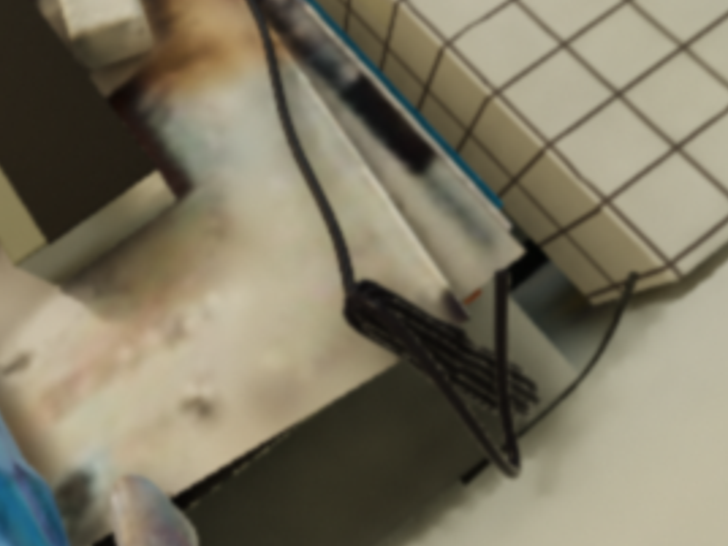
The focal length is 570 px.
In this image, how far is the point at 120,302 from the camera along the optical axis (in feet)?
0.68

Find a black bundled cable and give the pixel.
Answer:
[484, 387]

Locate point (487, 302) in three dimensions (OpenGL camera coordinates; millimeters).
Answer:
(54, -12, -297)

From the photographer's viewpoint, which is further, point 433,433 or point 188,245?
point 433,433

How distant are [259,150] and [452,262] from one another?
8.8 centimetres

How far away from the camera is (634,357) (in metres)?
0.29

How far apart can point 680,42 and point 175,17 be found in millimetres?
273

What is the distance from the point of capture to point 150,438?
7.78 inches

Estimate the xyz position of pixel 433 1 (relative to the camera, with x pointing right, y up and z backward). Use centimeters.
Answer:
(3.5, 15.9, -33.0)

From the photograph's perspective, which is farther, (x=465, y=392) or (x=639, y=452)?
(x=465, y=392)

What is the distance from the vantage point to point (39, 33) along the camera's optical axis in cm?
18.8

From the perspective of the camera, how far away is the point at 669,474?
6.97 inches

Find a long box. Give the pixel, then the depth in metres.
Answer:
[47,177], 0.177 metres

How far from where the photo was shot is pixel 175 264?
0.21 metres

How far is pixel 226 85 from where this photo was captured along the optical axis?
23.0cm

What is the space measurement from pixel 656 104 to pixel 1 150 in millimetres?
319

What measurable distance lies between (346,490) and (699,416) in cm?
14.2

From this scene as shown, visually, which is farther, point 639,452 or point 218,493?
point 218,493

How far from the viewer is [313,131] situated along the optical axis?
0.23m
